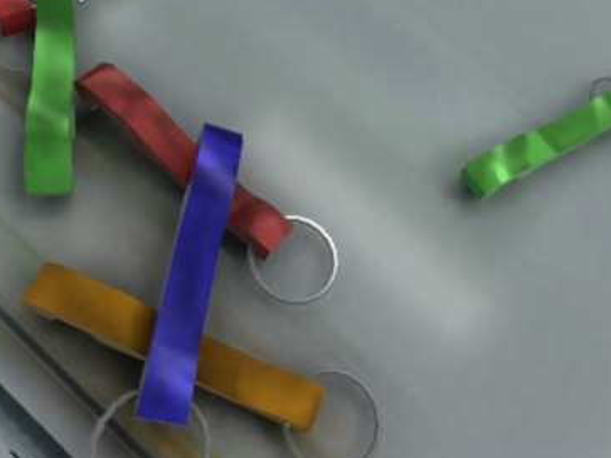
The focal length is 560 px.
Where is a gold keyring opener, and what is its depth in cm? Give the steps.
Position in the image: (293, 408)
Opposite edges: (213, 393), (380, 434)
Apparent size = sqrt((380 - 213)**2 + (434 - 393)**2) = 172 px
True size ~ 3.5 cm
Distance = focal length * true size / apparent size = 560 * 3.5 / 172 = 11.4 cm
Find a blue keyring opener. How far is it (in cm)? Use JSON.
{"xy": [185, 303], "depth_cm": 10.7}
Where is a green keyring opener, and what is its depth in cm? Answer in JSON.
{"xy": [56, 56], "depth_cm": 13.5}
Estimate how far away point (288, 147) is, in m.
0.144
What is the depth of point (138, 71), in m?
0.145
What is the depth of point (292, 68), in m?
0.155
